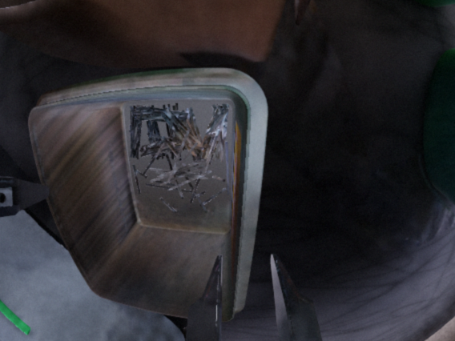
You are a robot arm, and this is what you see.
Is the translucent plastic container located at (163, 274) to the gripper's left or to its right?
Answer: left
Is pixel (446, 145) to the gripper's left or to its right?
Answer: right
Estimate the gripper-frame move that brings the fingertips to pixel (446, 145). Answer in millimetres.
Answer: right by 263 / up by 44 / forward by 80
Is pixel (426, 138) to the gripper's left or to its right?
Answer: right
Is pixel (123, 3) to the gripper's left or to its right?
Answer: left
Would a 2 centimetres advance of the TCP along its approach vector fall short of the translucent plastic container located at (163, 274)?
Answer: Yes.
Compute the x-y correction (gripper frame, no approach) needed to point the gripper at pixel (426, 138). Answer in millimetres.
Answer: right by 268 / up by 35
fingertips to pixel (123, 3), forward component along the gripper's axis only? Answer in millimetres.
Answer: 20
